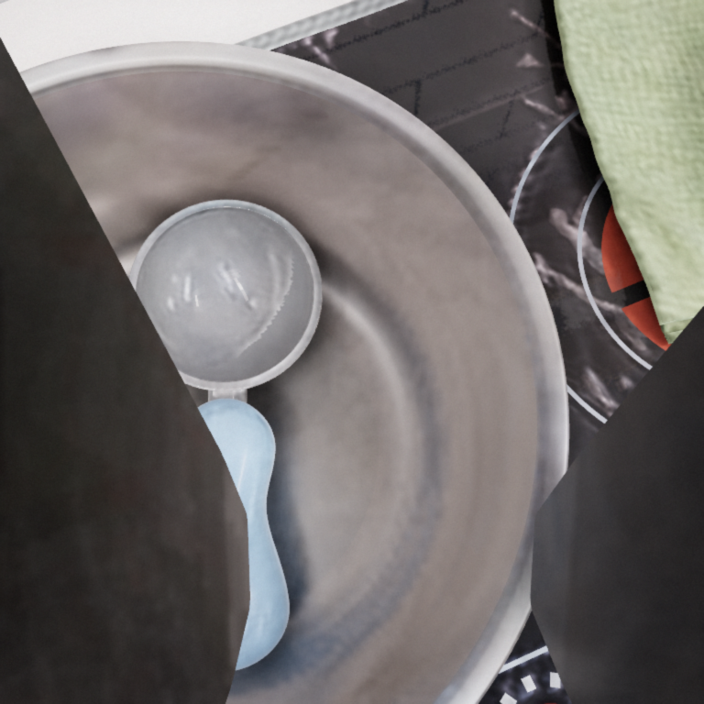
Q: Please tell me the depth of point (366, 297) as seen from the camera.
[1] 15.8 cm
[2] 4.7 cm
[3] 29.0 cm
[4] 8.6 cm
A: 1
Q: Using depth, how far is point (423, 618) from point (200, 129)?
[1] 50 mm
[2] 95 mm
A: 2
